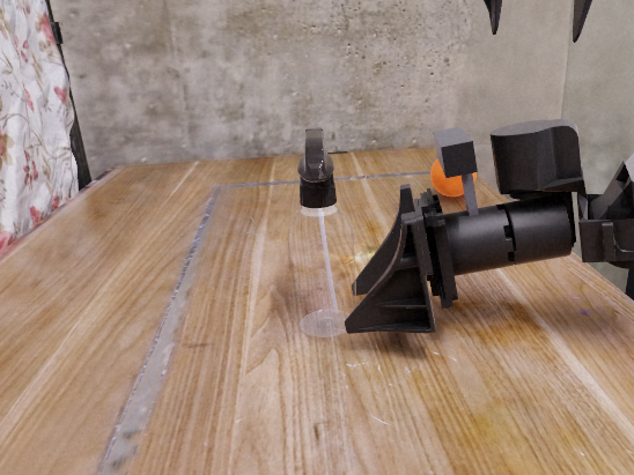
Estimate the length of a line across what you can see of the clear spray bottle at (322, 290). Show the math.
True size ≈ 12.0 cm
Endpoints: (319, 208), (325, 337)
Size in the image = √((325 - 319)² + (337 - 208)²) = 129 px
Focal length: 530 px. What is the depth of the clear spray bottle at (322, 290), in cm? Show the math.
Distance from the camera = focal length · true size / size in the image = 530 · 12.0 / 129 = 49.3 cm
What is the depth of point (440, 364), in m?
0.45
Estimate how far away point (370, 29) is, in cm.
114.6
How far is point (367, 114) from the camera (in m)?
1.21
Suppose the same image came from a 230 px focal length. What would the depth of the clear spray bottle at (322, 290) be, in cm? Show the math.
Distance from the camera = focal length · true size / size in the image = 230 · 12.0 / 129 = 21.4 cm
